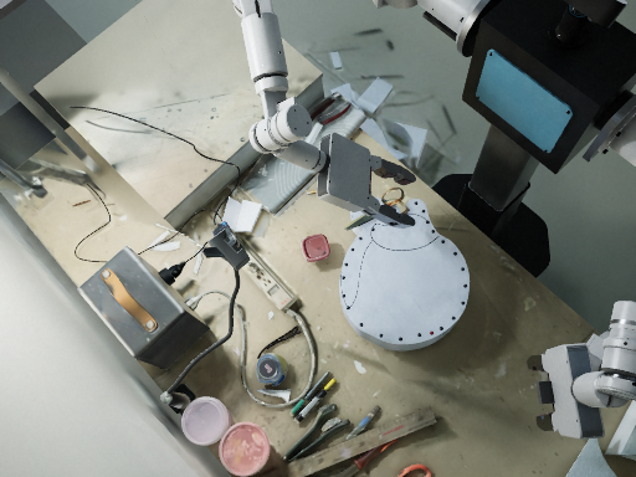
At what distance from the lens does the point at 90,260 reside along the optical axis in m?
1.68

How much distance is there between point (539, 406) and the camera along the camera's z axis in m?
1.44

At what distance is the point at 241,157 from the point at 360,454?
2.792 ft

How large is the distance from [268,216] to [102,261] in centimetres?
48.8

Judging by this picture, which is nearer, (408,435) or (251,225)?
(408,435)

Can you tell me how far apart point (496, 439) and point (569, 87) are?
2.734 feet

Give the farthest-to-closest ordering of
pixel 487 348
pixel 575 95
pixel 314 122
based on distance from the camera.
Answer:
pixel 314 122
pixel 487 348
pixel 575 95

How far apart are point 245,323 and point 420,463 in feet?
1.85

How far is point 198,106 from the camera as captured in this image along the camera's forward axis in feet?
5.47

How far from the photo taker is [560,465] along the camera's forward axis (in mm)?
1387

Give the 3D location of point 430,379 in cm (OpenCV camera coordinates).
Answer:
(28.3, 35.5, 148.1)

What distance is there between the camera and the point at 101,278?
140.7 cm

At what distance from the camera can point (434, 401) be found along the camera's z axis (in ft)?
4.80

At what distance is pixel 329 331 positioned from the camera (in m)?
1.55

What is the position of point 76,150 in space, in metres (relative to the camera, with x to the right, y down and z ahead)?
(-0.673, -0.244, 1.640)

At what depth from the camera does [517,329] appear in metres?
1.50

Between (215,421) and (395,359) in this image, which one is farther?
(395,359)
